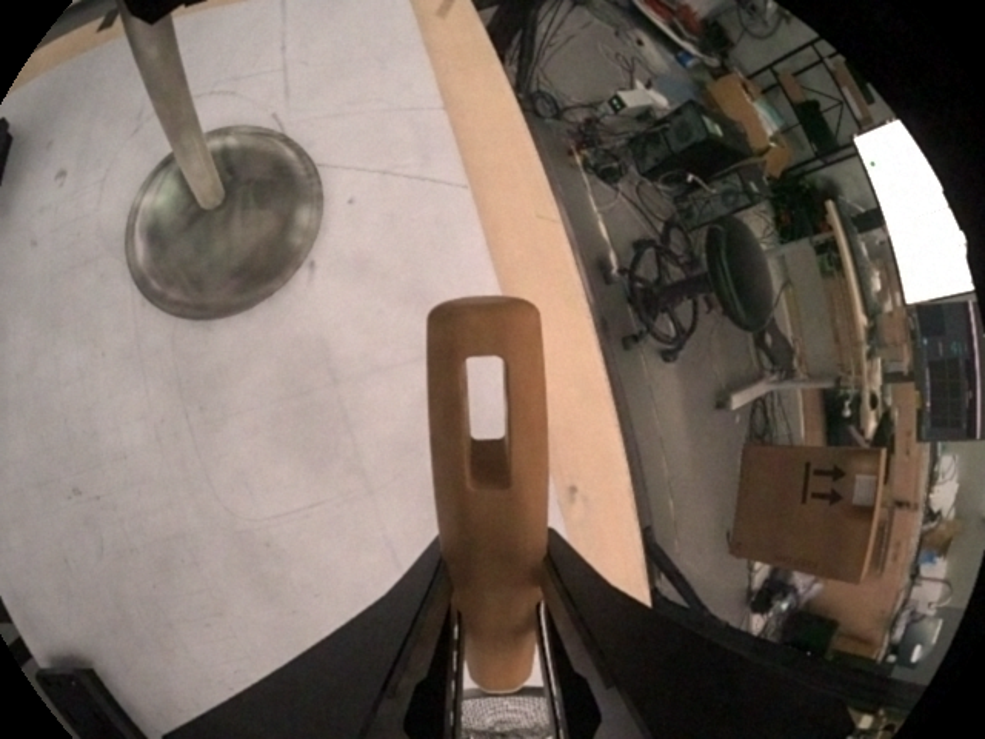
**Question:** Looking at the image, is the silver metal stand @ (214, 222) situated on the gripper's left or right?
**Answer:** left

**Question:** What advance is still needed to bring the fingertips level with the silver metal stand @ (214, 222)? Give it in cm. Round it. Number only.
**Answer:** 13

